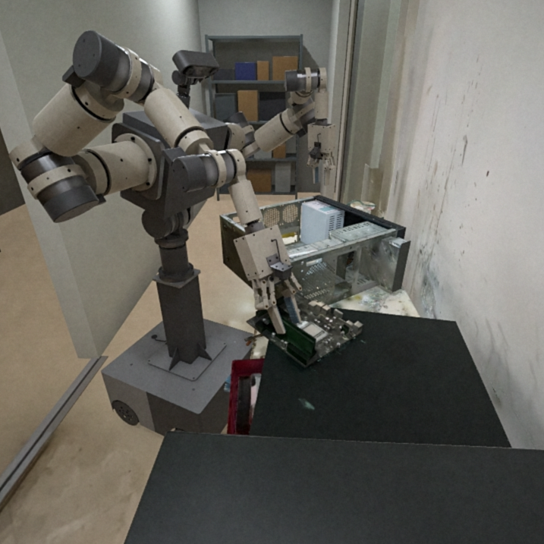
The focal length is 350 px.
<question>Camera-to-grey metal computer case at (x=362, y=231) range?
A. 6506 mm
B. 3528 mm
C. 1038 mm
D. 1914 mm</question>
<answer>C.</answer>
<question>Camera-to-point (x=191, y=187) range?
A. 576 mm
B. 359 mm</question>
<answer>A.</answer>
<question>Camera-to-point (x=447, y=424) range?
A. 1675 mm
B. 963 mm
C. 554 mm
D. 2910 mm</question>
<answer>C.</answer>
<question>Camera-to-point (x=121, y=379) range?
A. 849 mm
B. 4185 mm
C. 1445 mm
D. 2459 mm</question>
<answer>C.</answer>
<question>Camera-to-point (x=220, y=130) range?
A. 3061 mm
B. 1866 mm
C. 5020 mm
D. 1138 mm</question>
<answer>D.</answer>
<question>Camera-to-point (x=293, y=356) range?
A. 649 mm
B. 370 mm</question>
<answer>A.</answer>
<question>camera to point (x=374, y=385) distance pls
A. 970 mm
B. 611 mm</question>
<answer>B.</answer>
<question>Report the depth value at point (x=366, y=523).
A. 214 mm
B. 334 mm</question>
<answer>B.</answer>
